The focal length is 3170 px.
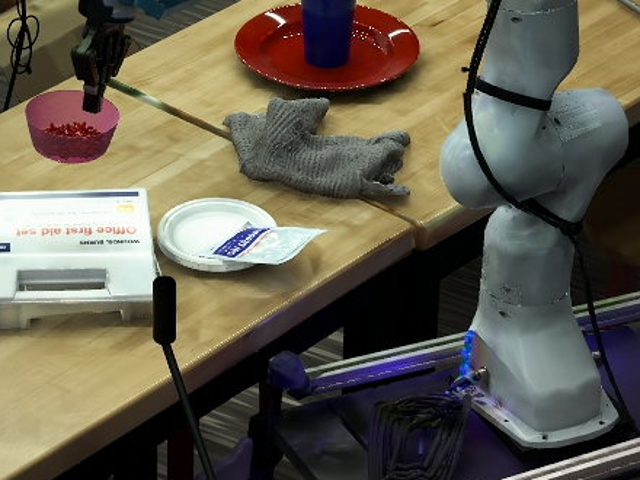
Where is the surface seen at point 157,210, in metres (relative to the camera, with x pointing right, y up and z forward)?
(-0.210, 0.039, 4.111)

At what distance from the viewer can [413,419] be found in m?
3.881

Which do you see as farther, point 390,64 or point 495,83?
point 390,64

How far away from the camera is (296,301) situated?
3943 millimetres

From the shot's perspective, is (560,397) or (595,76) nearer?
(560,397)

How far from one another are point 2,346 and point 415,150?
0.712 metres

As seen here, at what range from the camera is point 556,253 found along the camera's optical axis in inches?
151.22

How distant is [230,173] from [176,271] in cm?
25.0

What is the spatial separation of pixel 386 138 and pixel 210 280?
0.387 m

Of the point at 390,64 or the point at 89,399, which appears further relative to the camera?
the point at 390,64

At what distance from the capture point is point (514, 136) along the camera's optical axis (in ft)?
12.234

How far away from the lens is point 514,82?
12.217 ft

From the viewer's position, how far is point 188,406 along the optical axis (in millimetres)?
3500

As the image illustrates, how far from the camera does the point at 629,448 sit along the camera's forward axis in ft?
12.743

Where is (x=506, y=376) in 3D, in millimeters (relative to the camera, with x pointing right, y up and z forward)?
(229, -167, 3889)

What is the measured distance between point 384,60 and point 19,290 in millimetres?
807

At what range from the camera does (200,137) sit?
427.3 cm
